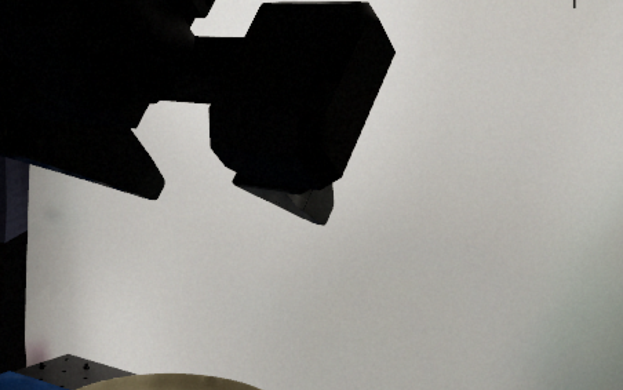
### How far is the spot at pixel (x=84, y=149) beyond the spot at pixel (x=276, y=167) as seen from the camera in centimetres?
Roughly 10.0 centimetres.

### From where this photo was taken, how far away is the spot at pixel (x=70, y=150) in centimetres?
Roughly 40.8 centimetres.

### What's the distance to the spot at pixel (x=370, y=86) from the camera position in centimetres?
Roughly 32.4 centimetres.

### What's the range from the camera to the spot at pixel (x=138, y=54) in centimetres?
Roughly 32.8 centimetres.

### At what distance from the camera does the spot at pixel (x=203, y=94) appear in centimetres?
Roughly 34.8 centimetres.

